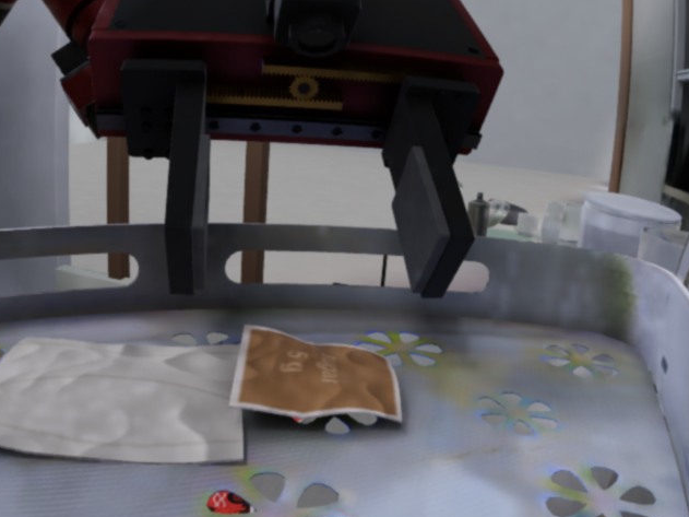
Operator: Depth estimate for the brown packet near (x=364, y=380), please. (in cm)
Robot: 14.4
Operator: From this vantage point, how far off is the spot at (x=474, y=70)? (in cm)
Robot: 19.2
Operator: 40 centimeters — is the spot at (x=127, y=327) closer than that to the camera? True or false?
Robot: true
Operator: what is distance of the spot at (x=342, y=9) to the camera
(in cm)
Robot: 15.1
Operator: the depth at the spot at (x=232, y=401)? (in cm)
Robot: 12.0
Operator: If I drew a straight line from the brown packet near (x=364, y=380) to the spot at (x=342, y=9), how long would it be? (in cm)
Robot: 10.5
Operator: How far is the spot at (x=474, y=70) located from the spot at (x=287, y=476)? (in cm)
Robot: 15.2
